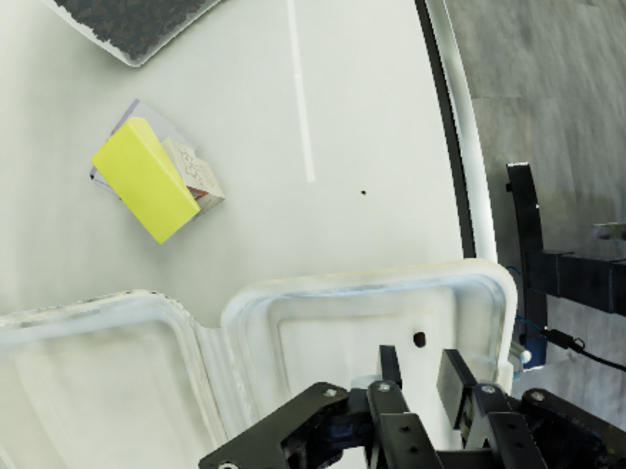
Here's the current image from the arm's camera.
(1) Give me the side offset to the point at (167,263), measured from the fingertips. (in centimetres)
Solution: 16 centimeters left.
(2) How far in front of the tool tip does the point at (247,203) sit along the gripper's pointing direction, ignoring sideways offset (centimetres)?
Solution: 7 centimeters.
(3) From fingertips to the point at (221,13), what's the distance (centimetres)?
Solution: 28 centimeters.
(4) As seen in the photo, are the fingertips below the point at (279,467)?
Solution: No.
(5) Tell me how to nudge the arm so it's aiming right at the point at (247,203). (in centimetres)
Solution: 10 centimeters left, then 8 centimeters up.
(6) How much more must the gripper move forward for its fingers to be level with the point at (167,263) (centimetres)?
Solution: 7 centimeters.
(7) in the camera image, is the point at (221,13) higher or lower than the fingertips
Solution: Higher.
